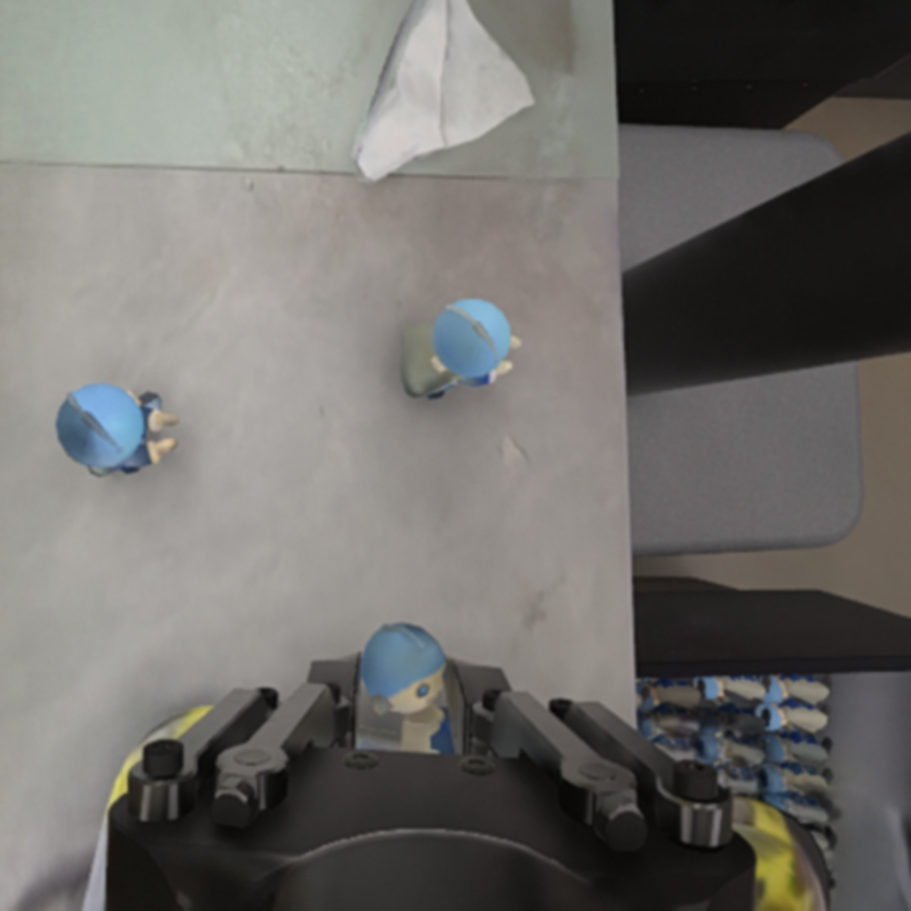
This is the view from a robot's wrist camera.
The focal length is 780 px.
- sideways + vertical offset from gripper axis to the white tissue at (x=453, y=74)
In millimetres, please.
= right by 21; up by 201
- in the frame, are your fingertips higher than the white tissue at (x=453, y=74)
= no
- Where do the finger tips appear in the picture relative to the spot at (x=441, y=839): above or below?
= above
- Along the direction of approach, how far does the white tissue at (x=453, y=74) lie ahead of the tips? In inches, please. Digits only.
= 2.7
